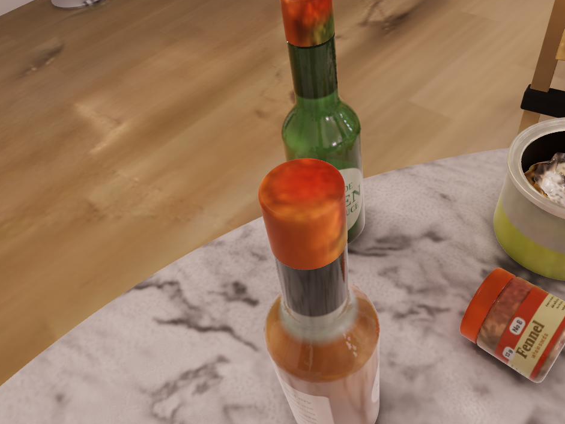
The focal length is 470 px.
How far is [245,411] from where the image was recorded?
27.6cm

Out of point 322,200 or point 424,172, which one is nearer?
point 322,200

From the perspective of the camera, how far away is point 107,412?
288 millimetres

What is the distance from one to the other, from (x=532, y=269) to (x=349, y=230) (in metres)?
0.119

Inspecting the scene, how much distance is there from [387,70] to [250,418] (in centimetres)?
166.8

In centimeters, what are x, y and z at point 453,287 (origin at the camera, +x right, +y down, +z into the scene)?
(11.1, 4.9, 30.8)

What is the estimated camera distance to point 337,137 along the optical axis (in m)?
0.271

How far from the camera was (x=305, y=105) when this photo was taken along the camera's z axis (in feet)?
0.865

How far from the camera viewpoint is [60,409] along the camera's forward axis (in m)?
0.294

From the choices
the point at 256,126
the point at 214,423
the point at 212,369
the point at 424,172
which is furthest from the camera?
the point at 256,126

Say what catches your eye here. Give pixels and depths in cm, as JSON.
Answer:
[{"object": "small jar", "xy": [520, 316], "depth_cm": 24.2}, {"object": "sauce bottle", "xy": [344, 322], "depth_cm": 18.0}]

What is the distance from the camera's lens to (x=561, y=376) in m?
0.262

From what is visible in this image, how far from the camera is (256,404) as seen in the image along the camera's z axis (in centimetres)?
27.8

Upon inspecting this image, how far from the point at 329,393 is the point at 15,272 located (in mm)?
1428

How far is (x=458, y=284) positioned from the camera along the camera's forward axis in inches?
12.16

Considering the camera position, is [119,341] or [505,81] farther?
[505,81]

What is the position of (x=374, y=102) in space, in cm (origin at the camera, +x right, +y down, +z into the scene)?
(32.1, -37.8, 164.3)

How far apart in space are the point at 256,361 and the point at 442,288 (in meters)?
0.129
